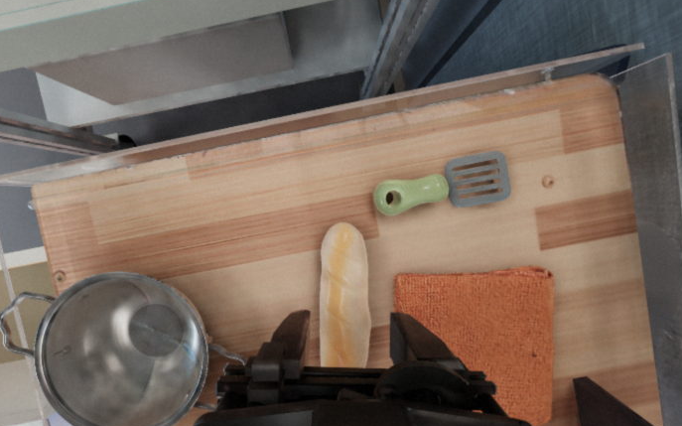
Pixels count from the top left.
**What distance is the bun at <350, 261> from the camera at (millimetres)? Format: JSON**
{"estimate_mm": 154}

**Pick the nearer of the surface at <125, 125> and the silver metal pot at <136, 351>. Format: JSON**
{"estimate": "silver metal pot at <136, 351>"}

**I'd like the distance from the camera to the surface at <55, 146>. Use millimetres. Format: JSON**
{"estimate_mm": 469}

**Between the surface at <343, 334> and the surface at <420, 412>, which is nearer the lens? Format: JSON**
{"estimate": "surface at <420, 412>"}

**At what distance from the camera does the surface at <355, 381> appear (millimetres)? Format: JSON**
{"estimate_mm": 97}

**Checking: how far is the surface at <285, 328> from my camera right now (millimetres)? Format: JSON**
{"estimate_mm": 120}

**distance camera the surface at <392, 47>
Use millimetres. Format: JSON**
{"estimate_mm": 370}

